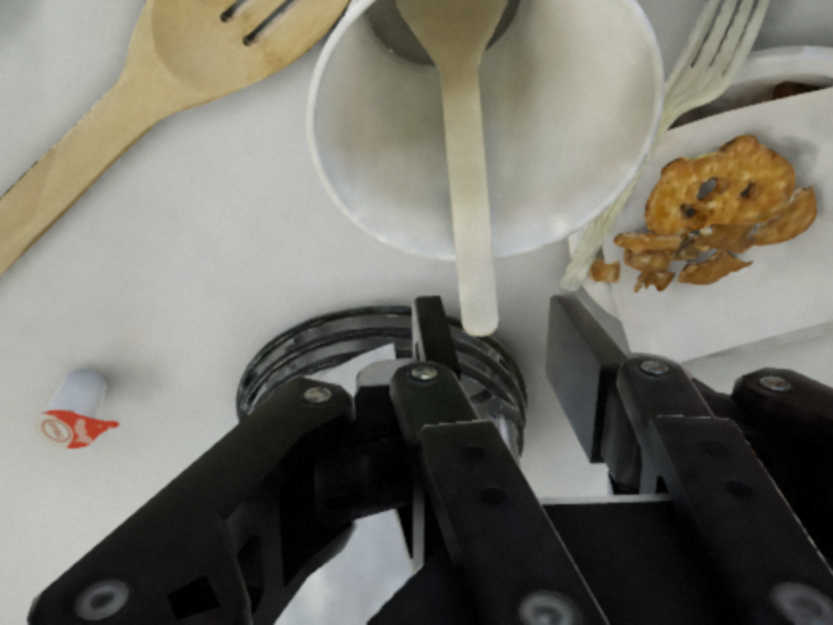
what's the side-to-side gap from the fingers to the pretzel at pixel 658,217
Tell me briefly.
98 mm right, more or less.
The beige utensil at pixel 431,3: does the gripper go up or down in its camera picture to point straight at it? Tell me briefly.
The answer is up.
How far forward of the tool tip is the beige fork at pixel 700,91, along the tool axis? Tell me briefly.
Approximately 112 mm.
